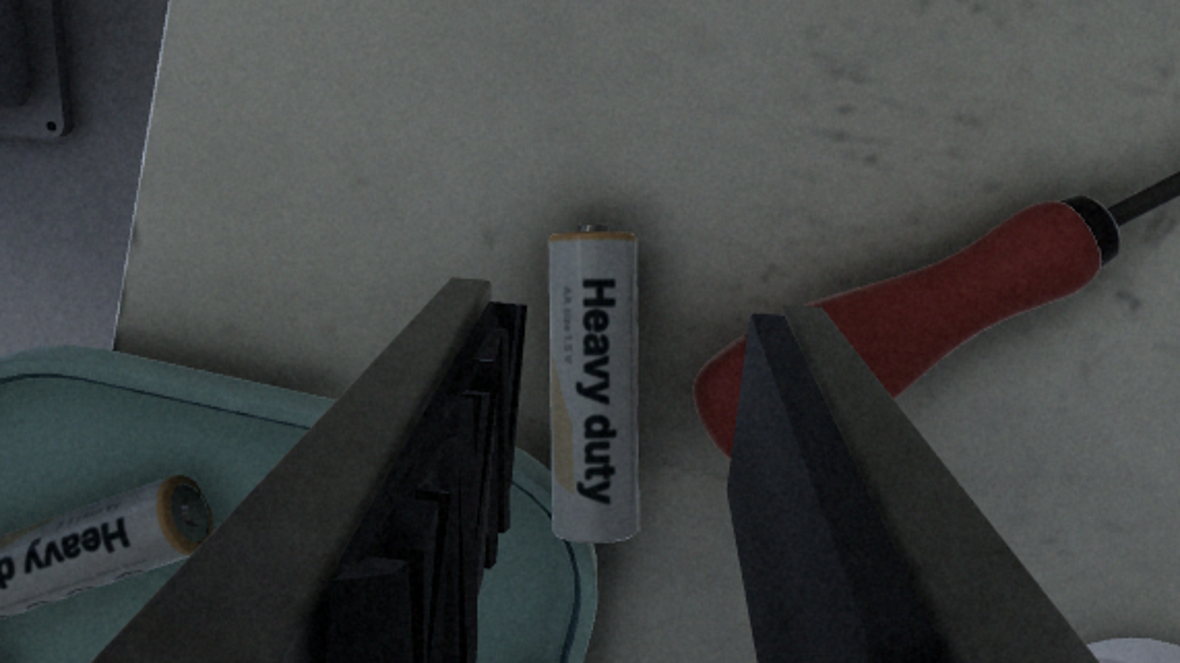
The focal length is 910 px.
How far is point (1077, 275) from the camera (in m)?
0.14
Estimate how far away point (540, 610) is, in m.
0.17
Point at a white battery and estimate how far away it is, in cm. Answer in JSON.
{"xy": [608, 428], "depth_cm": 14.2}
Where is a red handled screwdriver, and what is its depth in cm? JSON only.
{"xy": [933, 310], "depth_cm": 14.1}
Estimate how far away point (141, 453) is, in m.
0.16
